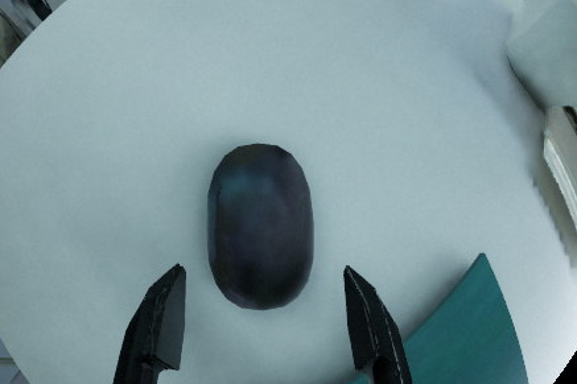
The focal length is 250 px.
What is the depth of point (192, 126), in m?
0.179
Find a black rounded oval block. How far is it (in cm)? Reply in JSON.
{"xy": [243, 215], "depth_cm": 12.5}
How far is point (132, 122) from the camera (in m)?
0.180
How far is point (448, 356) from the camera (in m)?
0.107
